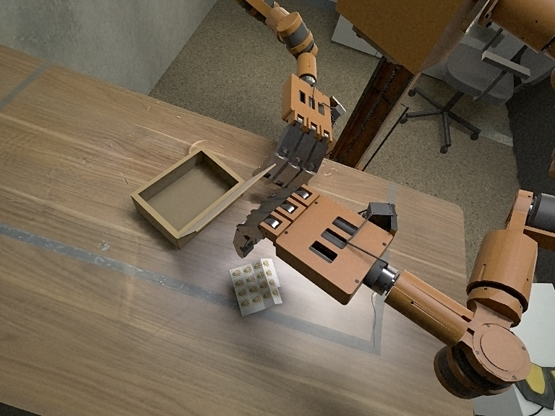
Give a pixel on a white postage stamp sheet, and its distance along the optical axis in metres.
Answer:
(254,292), 0.655 metres

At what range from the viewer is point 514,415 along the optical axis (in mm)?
1245

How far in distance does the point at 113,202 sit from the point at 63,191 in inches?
4.32

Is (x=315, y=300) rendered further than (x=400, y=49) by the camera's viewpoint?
No

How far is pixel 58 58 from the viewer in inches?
47.60

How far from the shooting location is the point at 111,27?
1.455 m

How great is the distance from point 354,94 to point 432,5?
1.826 m

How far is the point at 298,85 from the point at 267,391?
0.639 m

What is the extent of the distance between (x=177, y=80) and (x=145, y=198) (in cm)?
170.3

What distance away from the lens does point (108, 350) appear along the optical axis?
56.1 cm

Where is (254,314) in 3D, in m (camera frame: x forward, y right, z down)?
(0.639, -0.047, 0.221)

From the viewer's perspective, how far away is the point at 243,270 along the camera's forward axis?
67.4 cm

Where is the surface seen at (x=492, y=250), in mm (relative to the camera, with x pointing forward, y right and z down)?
(457, 318, 64)

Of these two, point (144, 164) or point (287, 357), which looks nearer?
point (287, 357)

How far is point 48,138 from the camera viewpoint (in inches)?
29.49

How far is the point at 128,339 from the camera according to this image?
22.65 inches

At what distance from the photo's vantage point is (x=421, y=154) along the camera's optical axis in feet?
7.272

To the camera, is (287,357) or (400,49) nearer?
(287,357)
